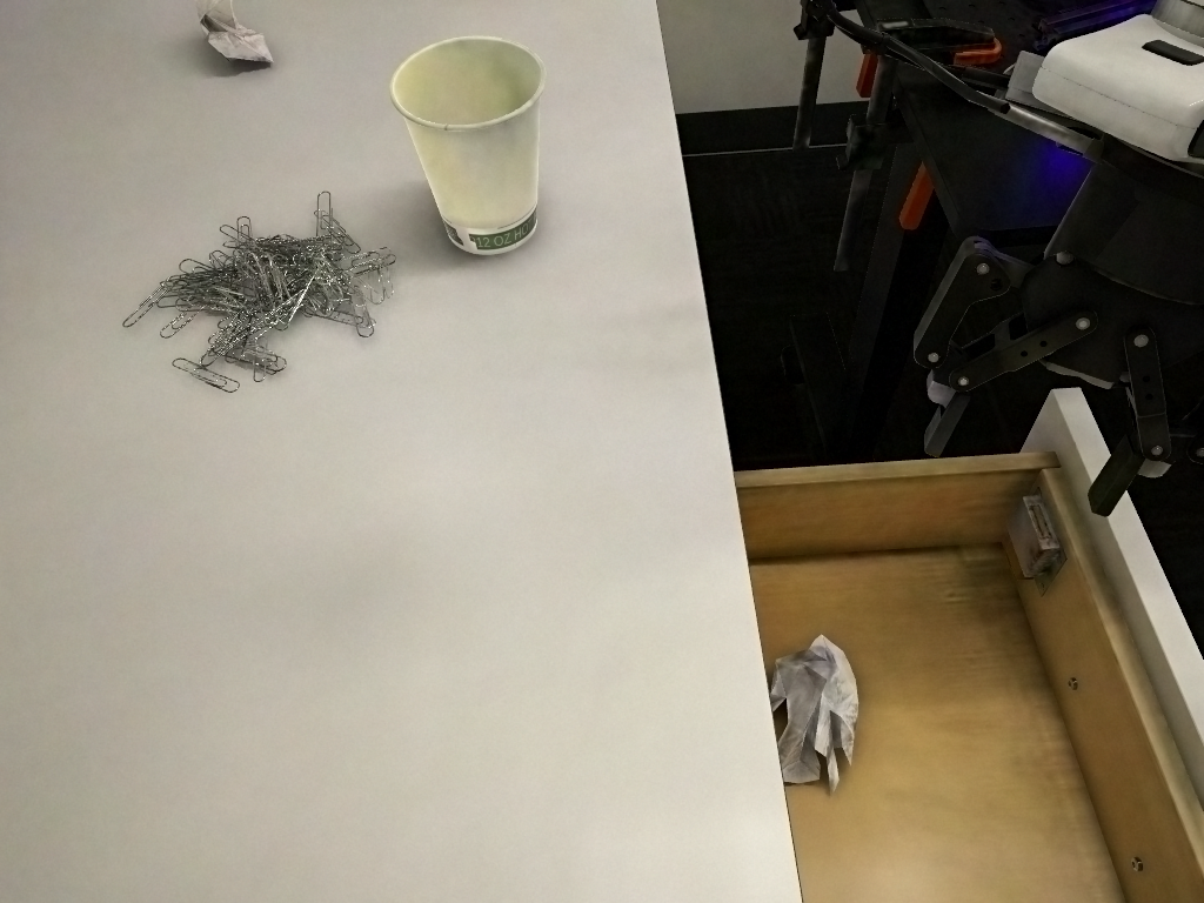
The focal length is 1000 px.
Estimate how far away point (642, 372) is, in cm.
56.9
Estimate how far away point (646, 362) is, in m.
0.573
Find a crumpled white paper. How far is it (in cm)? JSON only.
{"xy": [807, 682], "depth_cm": 58.9}
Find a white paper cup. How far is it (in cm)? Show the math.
Position in the image: (468, 153)
Opposite edges: (449, 38), (532, 235)
Span in the image = sqrt((532 - 449)^2 + (235 - 38)^2) = 214 px
True span: about 12.4 cm
Distance = focal length * true span / span in the image = 1000 * 12.4 / 214 = 57.9 cm
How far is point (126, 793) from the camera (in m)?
0.437
